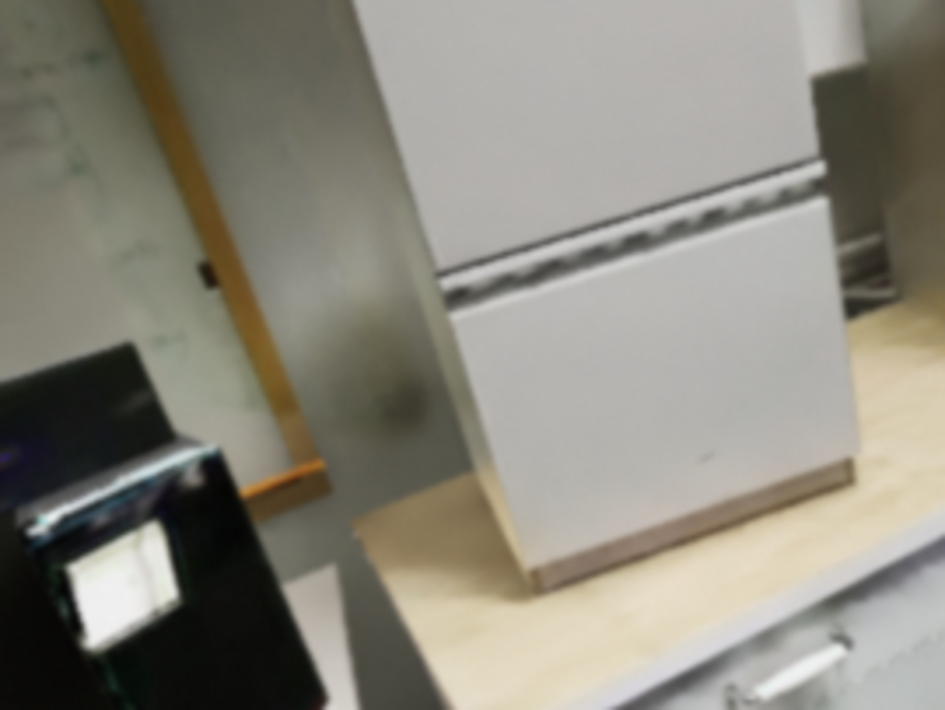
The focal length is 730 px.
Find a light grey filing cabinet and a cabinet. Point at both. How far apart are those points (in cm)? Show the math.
Light grey filing cabinet: pixel (568, 141), depth ≈ 63.5 cm
Cabinet: pixel (869, 638), depth ≈ 74.1 cm
Gap across the image ≈ 55.8 cm
Depth gap = 74.1 - 63.5 = 10.6 cm
Straight-line distance = √(gap across the image² + depth gap²) = √(55.8² + 10.6²) = 56.8 cm
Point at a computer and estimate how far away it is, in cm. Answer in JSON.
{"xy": [148, 575], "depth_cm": 70.7}
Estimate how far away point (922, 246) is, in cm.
130.6
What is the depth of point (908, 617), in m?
0.75
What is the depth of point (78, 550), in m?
0.67
